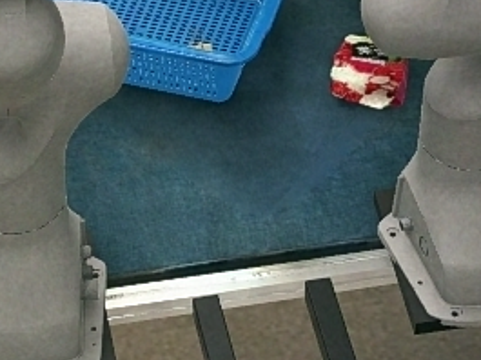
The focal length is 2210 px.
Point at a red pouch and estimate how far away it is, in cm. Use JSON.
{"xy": [353, 82], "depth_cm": 263.8}
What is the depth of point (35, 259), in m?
2.351
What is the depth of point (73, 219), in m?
2.404
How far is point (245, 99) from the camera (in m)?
2.662
